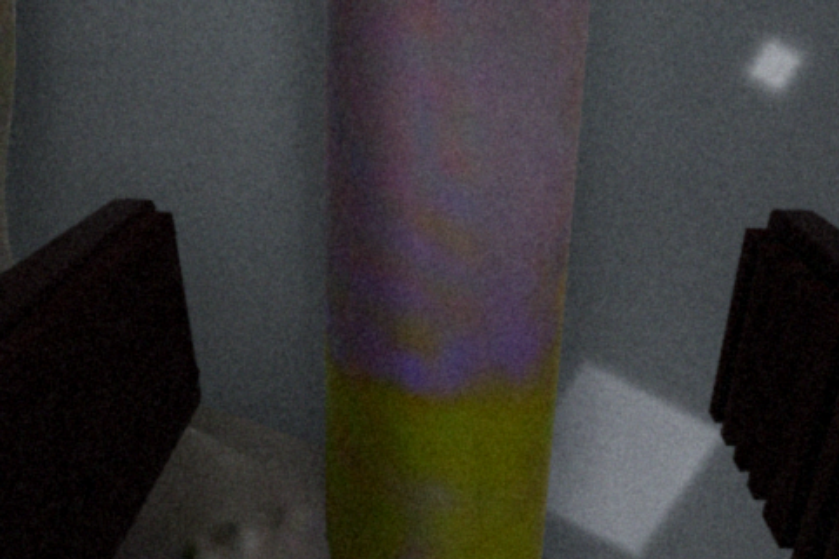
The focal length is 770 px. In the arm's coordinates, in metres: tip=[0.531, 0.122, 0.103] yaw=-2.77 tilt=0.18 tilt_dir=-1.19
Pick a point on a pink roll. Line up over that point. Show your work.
Pink roll: at (448, 410)
Spot straight below the gripper: (459, 291)
Error right in the image ≈ 0.000 m
Error up in the image ≈ -0.015 m
Image right, in the arm's axes = (cos(yaw), sin(yaw)) = (cos(-2.77), sin(-2.77)) = (-0.932, -0.363)
Image up, in the arm's axes = (-sin(yaw), cos(yaw)) = (0.363, -0.932)
Move = error right × image right + error up × image up = 0.000 × (-0.932, -0.363) + (-0.015) × (0.363, -0.932) = (-0.005, 0.014) m
Goal = tip + move = (0.531, 0.122) + (-0.005, 0.014) = (0.526, 0.136) m
Distance to move = √((-0.005)² + 0.014²) = 0.015 m
Already lined up (within 0.02 m)? 0.015 < 0.02, so yes
